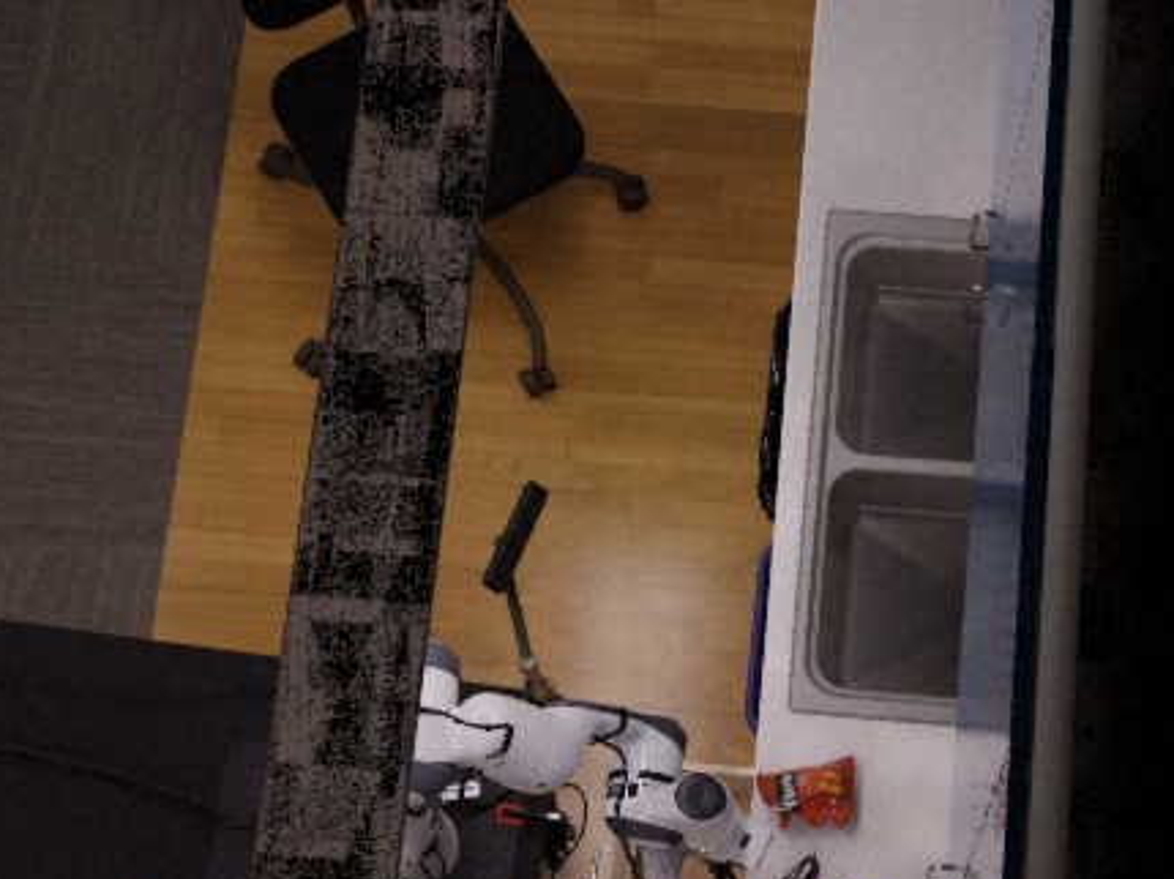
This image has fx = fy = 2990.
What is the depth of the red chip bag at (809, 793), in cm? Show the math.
True size ≈ 13.1 cm
Opposite edges: (762, 796), (851, 792)
Size in the image = √((851 - 762)² + (796 - 792)²) = 89 px
Depth = focal length · true size / size in the image = 2990 · 13.1 / 89 = 440.1 cm
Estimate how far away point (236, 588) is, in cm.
549.0
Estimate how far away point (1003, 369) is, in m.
3.571
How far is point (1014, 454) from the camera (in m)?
3.267
